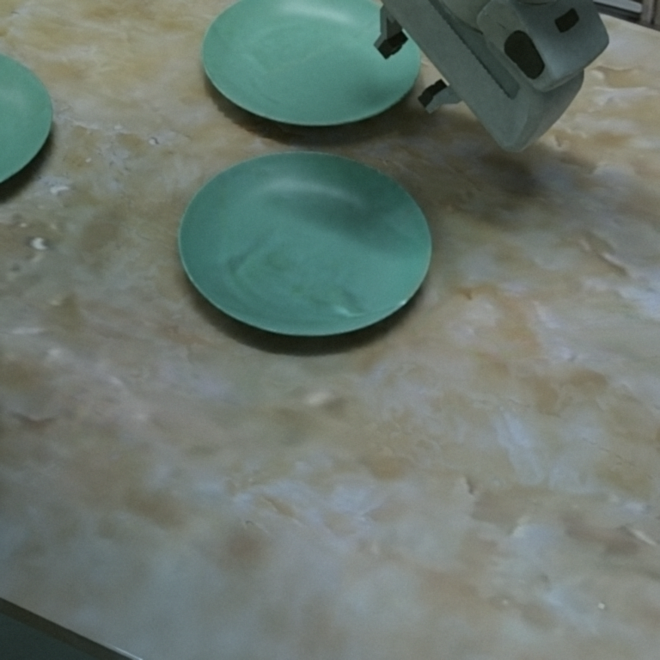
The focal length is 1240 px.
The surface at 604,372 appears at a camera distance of thirty-three inches.
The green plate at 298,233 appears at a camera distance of thirty-five inches.
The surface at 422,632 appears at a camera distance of twenty-eight inches.
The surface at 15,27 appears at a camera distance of forty inches.
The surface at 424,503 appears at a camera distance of thirty inches.
